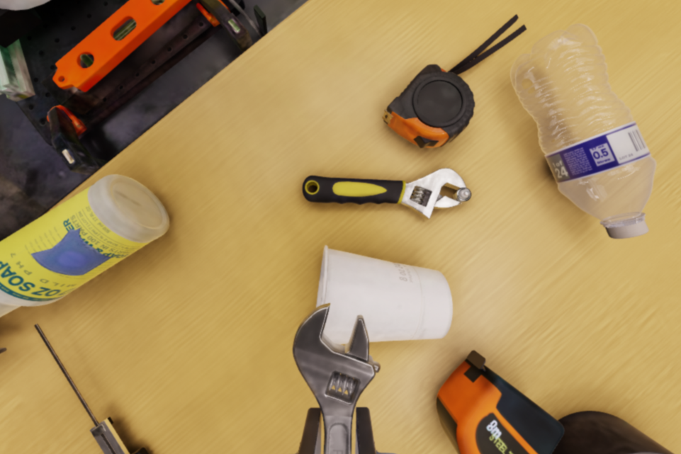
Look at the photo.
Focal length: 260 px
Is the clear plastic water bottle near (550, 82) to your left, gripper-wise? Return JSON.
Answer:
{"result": false}
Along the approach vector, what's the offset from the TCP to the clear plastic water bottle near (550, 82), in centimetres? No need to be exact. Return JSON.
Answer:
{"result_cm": 7}
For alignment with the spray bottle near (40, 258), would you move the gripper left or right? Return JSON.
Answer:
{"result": "left"}
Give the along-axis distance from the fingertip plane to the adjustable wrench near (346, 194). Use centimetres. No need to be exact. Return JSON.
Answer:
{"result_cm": 11}
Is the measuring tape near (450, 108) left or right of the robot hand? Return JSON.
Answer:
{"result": "right"}
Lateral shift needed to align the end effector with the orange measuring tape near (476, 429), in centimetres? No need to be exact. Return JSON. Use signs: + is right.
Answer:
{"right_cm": 11}
